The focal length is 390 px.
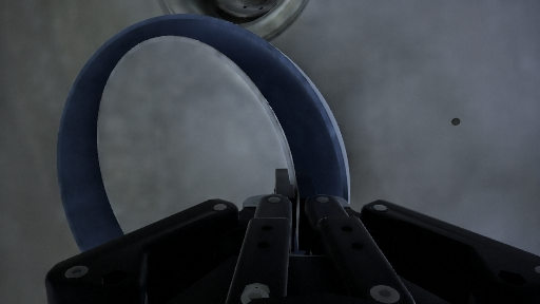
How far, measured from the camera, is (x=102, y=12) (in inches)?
10.69

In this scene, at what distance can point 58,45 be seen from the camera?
28.2cm

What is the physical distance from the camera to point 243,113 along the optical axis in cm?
19.8

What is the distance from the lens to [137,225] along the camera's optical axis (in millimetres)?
233

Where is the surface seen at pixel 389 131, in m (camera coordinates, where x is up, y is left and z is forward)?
(0.012, -0.067, 0.216)

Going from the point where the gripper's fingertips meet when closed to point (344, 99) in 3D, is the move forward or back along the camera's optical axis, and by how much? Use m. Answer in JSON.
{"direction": "forward", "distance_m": 0.044}

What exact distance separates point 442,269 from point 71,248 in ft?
0.908

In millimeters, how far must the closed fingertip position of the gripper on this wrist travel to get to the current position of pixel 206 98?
71

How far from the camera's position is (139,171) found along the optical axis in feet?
0.776

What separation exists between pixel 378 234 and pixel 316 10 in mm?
146

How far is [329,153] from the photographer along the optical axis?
0.216m

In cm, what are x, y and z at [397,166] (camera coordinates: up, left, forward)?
(-0.8, -7.2, 21.8)

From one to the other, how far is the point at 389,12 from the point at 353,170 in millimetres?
89

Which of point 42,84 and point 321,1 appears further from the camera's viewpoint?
point 42,84

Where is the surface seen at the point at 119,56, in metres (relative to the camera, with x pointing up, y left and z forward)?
(0.052, 0.082, 0.210)

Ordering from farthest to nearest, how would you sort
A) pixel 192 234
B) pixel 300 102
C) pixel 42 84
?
pixel 42 84 > pixel 300 102 > pixel 192 234

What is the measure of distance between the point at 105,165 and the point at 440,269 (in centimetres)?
19.0

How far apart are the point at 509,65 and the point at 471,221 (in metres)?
0.082

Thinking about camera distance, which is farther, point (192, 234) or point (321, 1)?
point (321, 1)

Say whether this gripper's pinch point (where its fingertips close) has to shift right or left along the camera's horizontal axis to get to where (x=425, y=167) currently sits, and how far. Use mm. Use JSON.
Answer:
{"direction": "right", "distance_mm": 76}

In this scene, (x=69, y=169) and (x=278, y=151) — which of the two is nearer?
(x=278, y=151)

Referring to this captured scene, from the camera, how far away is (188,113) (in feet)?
0.724

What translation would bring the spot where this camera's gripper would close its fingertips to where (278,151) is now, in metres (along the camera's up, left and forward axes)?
(0.017, 0.006, 0.006)

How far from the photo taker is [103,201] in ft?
0.812

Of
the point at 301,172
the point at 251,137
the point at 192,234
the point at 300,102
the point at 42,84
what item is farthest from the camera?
the point at 42,84

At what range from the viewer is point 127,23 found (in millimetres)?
267

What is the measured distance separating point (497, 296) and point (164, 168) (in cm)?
19.3
